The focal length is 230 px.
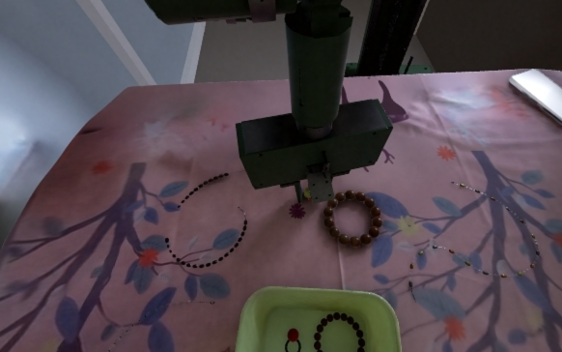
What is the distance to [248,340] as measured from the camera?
264mm

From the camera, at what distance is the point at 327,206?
1.188 feet

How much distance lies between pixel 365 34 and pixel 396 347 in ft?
2.610

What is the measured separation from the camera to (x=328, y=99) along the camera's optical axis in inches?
6.98

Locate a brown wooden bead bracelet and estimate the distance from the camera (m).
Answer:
(339, 197), 0.359 m

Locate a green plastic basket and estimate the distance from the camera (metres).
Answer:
(268, 314), 0.303 metres

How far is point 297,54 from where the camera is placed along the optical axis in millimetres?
152

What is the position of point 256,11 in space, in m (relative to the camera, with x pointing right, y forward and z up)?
(-0.010, 0.118, 0.081)

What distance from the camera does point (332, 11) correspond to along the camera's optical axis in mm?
130

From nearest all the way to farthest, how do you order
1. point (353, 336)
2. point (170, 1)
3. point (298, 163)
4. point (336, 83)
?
point (170, 1) → point (336, 83) → point (298, 163) → point (353, 336)

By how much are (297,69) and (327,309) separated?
28.8cm

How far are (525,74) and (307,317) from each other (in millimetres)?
679

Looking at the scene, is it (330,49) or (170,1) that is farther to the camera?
(330,49)

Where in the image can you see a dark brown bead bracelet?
[360, 343]

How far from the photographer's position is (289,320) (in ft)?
0.975

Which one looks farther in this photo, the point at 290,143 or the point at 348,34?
the point at 290,143

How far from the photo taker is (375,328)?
26.8 centimetres

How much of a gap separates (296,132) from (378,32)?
2.270 ft

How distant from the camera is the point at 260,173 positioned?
0.830 ft

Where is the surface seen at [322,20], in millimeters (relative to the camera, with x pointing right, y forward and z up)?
(26, 134, 90)
